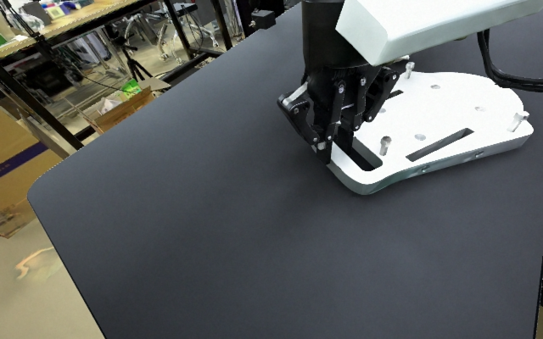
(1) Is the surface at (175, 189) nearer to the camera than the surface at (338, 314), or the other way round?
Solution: That would be the surface at (338, 314).
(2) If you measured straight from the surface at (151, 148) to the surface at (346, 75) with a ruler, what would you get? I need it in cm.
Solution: They're about 37.1 centimeters apart.
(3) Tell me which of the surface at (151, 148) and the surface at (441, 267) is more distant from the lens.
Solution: The surface at (151, 148) is the more distant one.
